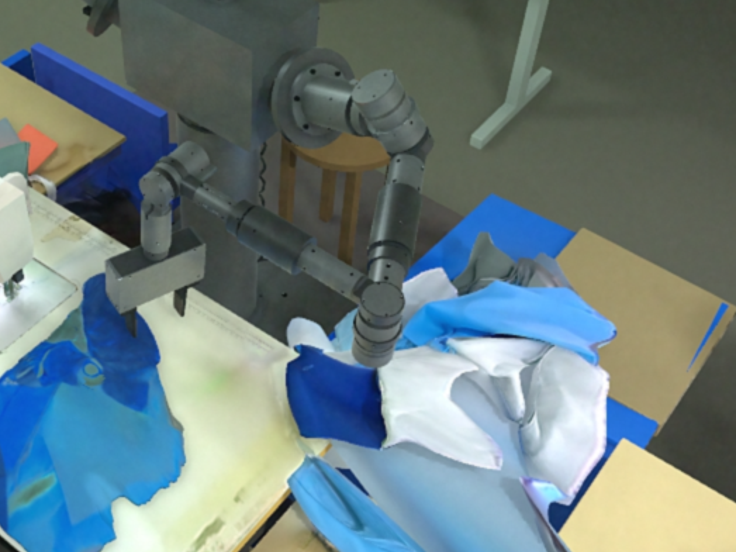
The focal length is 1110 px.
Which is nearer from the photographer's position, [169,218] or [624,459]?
[169,218]

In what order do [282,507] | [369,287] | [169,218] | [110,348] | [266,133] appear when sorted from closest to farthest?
[369,287]
[169,218]
[110,348]
[266,133]
[282,507]

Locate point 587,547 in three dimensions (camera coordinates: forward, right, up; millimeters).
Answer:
(1708, 336, -415)

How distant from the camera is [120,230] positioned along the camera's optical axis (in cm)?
272.1

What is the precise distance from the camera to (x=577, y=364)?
174.4 cm

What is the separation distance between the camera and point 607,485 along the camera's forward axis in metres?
1.787

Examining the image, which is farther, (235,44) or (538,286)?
(538,286)

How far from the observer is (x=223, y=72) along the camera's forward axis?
1.817 meters

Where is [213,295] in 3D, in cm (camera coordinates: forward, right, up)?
(229.3, -32.3, -4.0)

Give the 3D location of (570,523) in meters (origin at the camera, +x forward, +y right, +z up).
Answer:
(1.733, 0.315, -0.384)

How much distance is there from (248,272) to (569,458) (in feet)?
2.885

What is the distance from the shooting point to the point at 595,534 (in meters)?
1.724

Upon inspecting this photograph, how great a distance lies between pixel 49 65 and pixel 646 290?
152.1 cm

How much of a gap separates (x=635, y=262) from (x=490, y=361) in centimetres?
64.4

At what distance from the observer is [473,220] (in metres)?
2.375

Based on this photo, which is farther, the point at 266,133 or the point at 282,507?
the point at 282,507

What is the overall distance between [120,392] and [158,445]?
116 millimetres

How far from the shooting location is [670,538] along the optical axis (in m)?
1.732

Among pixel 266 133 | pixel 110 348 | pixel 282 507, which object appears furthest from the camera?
pixel 282 507

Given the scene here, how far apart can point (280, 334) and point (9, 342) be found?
2.471 ft

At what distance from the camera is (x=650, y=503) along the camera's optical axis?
69.76 inches

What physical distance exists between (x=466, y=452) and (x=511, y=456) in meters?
0.107

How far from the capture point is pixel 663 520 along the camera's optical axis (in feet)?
5.752
